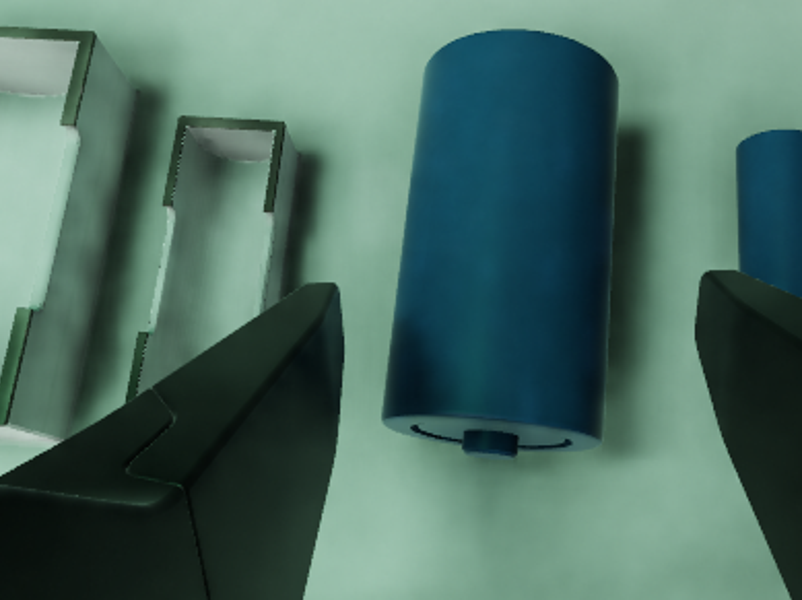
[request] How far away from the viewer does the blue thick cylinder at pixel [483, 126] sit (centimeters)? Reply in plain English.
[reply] It's 12.7 cm away.
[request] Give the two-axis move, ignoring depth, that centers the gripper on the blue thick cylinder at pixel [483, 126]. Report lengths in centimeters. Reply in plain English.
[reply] Move the gripper 0.4 cm left and 1.8 cm up.
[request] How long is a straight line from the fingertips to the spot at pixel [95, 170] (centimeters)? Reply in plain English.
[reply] About 8.2 cm from the spot at pixel [95, 170].
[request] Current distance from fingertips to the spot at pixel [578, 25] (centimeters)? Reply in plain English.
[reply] The spot at pixel [578, 25] is 7.8 cm away.
